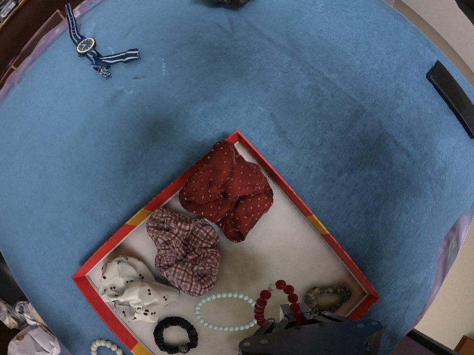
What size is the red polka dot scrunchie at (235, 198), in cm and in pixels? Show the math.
Physical span ~ 7.1 cm
Opposite edges: (208, 220), (252, 162)
Span in pixels = sqrt((252 - 208)**2 + (220 - 162)**2) = 73 px
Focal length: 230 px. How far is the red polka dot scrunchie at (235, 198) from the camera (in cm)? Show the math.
Distance = focal length * physical span / span in pixels = 230 * 7.1 / 73 = 22.4 cm
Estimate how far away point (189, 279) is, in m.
0.21
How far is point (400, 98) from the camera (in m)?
0.28
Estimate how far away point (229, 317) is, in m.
0.23
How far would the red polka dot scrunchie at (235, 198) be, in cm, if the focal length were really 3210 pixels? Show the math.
Distance = focal length * physical span / span in pixels = 3210 * 7.1 / 73 = 312.2 cm
